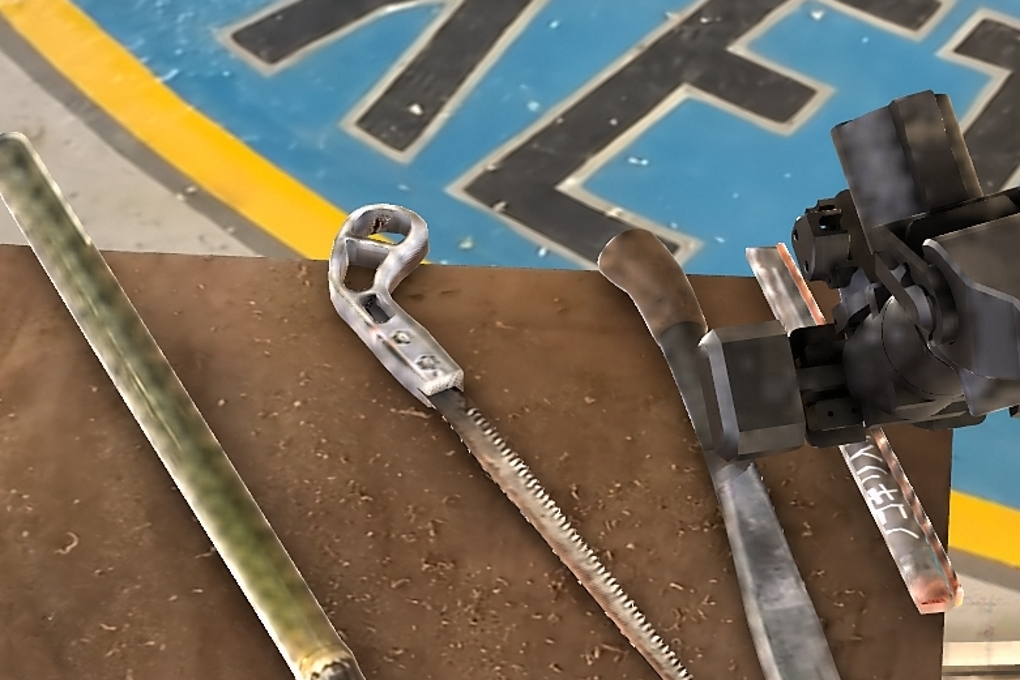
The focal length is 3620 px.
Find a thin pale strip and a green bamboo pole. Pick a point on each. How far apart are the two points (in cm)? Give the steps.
Thin pale strip: at (959, 659), depth ≈ 275.9 cm
Green bamboo pole: at (54, 221), depth ≈ 191.7 cm
Offset in the image plane ≈ 62.0 cm
Depth offset = 275.9 − 191.7 = 84.2 cm
Straight-line distance = √(offset in the image plane² + depth offset²) = √(62.0² + 84.2²) = 104.6 cm
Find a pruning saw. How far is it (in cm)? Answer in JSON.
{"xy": [435, 368], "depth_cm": 185.3}
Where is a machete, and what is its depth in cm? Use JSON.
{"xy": [743, 492], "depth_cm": 179.8}
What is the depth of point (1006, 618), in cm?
279.9
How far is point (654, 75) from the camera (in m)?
3.281
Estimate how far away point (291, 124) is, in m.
3.243
